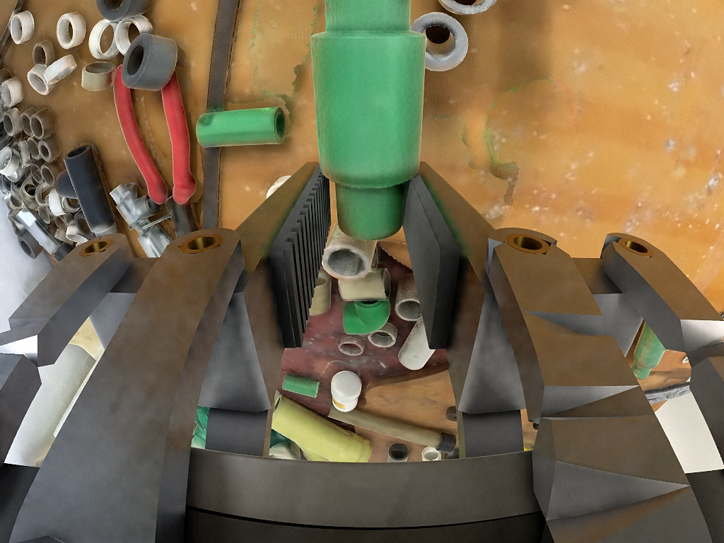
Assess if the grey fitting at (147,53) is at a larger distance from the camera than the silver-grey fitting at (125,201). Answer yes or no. no
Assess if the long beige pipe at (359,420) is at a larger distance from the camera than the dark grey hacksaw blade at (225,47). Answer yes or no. yes
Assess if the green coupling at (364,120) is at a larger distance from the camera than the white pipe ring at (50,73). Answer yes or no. no
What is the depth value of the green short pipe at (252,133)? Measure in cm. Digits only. 17.8
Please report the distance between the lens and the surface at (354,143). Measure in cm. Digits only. 7.9
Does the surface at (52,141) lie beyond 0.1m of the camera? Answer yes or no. yes
